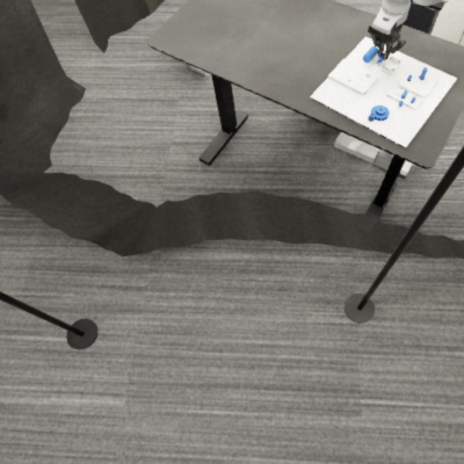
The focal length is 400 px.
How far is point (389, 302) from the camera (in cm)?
186.4
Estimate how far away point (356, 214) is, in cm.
207.0
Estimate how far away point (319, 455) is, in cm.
160.0
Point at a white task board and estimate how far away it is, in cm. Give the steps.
Pixel: (341, 96)
Opposite edges: (338, 64), (431, 113)
Apparent size = √((431 − 338)² + (113 − 64)²) = 105 px
Actual size ≈ 37.9 cm
Distance = focal length × actual size / apparent size = 400 × 37.9 / 105 = 144.4 cm
